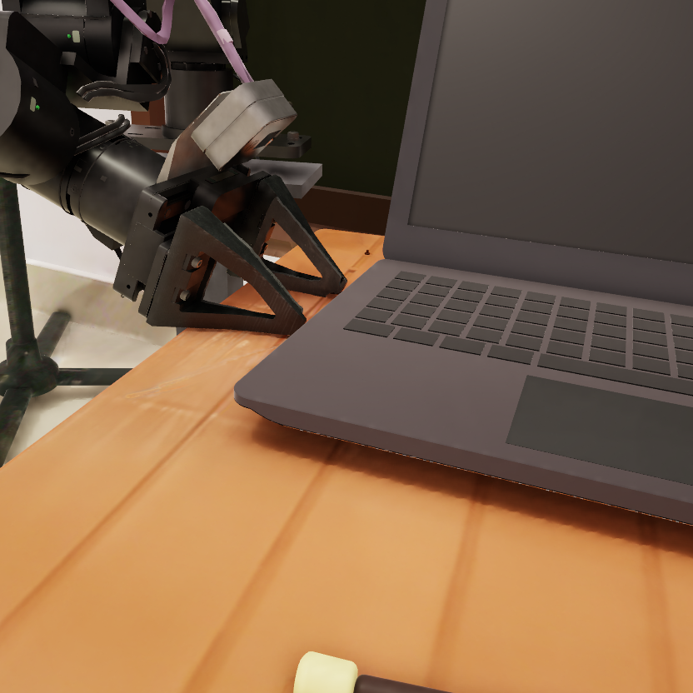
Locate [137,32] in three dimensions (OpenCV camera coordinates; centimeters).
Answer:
(-12.1, -18.1, 41.0)

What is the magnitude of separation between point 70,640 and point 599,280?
33.2 centimetres

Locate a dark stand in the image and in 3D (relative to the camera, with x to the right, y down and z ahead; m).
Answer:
(31, 359), at (-0.498, 0.020, 1.128)

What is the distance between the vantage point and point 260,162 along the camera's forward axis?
0.713 meters

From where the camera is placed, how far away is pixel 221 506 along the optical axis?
0.253m

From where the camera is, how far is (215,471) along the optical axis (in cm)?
27.1

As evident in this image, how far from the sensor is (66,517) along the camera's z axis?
24.3 cm

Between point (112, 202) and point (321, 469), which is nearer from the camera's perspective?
point (321, 469)

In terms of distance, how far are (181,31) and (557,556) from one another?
51.7 cm

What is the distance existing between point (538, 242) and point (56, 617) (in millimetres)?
325

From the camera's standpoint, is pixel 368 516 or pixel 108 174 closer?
pixel 368 516

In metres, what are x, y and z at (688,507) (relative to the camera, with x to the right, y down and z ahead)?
(0.108, 0.051, 0.232)

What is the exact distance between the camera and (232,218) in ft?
1.444

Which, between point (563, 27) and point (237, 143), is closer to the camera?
point (237, 143)

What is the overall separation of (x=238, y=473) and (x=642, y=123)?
0.991 ft

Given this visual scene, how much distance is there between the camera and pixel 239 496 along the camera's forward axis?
258 mm

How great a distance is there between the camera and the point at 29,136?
0.344 meters

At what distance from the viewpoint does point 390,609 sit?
21.4cm
